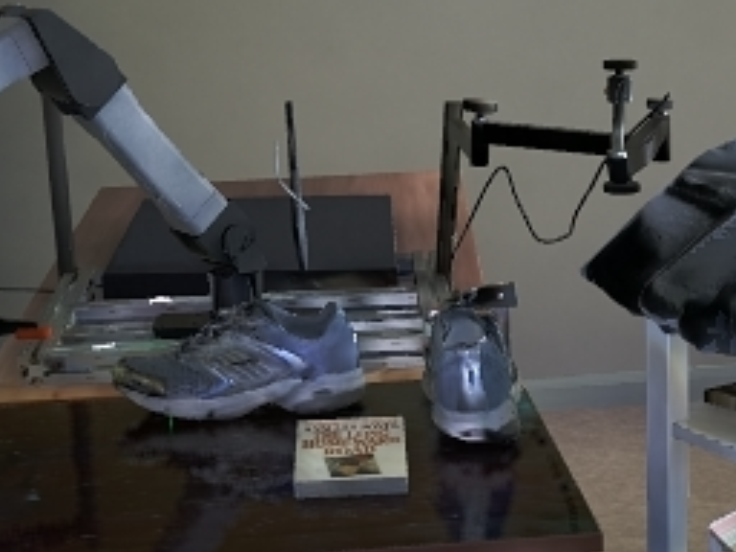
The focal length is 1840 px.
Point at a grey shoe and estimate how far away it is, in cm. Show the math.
Pixel: (329, 357)
Edge pixels: (115, 367), (359, 352)
Span in the image = sqrt((359 - 115)^2 + (367 - 352)^2) = 244 px
True span: about 25.8 cm
Depth = focal length * true span / span in the image = 1840 * 25.8 / 244 = 194.6 cm
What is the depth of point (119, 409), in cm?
198.3
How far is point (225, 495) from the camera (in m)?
1.720
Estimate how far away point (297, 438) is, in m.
1.820
